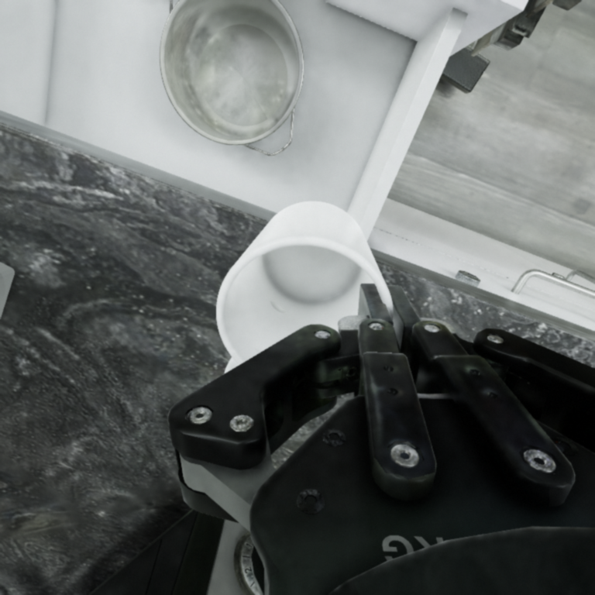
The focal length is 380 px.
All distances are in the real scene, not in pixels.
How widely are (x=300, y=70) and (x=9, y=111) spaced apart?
26.5 centimetres

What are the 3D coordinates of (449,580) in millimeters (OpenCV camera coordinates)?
(15, 29, 39)

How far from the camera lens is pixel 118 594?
316 mm

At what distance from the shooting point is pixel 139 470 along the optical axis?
333mm

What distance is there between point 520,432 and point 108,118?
0.45 metres

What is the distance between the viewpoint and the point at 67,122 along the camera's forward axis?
0.39m

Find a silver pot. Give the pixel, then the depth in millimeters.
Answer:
(228, 70), 368 millimeters

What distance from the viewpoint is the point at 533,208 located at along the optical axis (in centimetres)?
106.7

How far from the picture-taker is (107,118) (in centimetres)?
39.1

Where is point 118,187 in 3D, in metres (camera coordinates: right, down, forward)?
(-0.112, -0.069, 0.242)

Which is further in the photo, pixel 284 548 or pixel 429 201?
pixel 429 201

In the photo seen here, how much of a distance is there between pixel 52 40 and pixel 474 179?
0.99 metres

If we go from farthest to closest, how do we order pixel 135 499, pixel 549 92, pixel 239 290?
pixel 549 92, pixel 135 499, pixel 239 290

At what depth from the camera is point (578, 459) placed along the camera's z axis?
0.08 metres

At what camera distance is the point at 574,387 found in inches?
4.00

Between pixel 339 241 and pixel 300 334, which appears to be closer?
pixel 300 334

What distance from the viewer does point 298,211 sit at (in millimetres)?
187

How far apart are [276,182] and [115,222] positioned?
0.651ft
